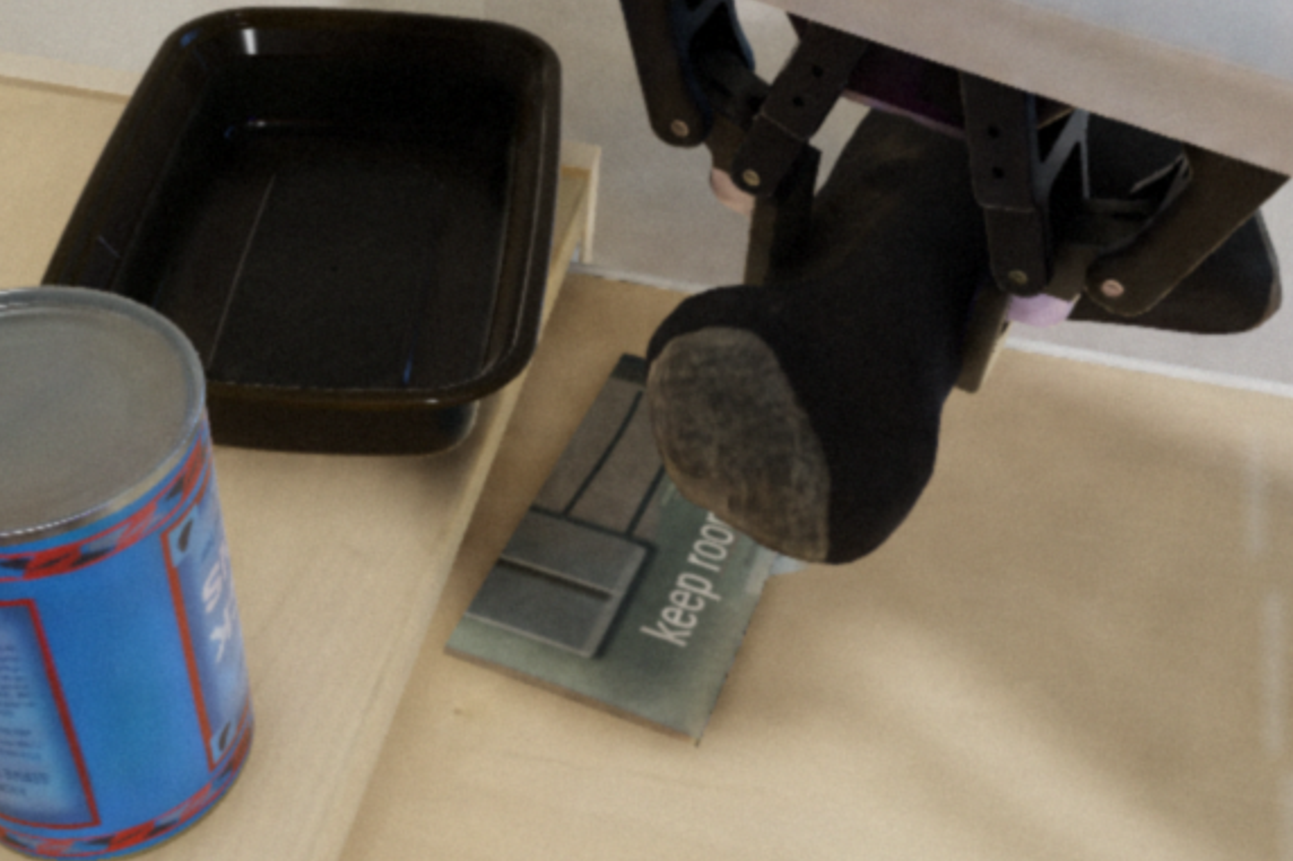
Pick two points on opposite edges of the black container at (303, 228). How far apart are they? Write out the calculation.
Physical size: about 15.2 cm
Edges: (73, 207), (551, 251)
Size in the image = sqrt((551 - 73)^2 + (251 - 207)^2) = 480 px
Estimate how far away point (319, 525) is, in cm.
41.1
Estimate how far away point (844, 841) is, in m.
0.380
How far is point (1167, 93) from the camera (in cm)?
14.7
